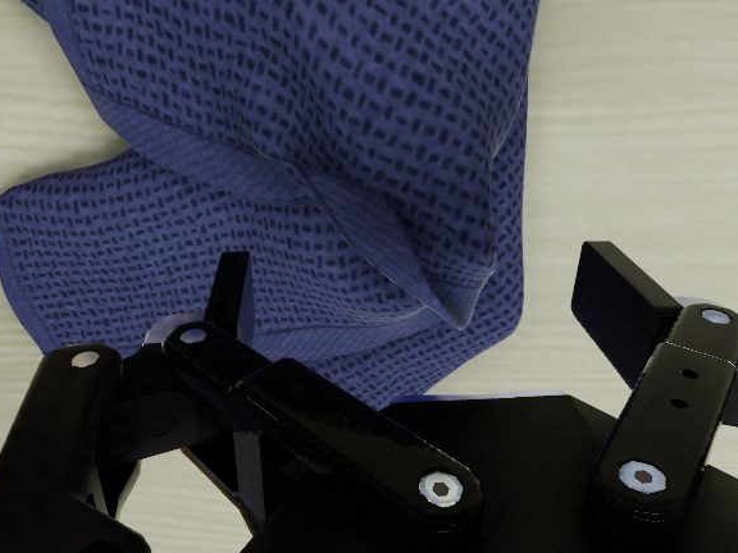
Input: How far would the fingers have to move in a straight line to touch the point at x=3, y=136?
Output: 5.6 in.
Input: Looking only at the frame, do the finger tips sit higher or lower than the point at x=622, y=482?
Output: Higher.
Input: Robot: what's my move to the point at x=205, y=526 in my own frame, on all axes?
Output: Left: 3.2 in / down: 6.6 in / forward: 2.2 in.
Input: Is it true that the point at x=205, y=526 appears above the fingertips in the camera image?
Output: No.
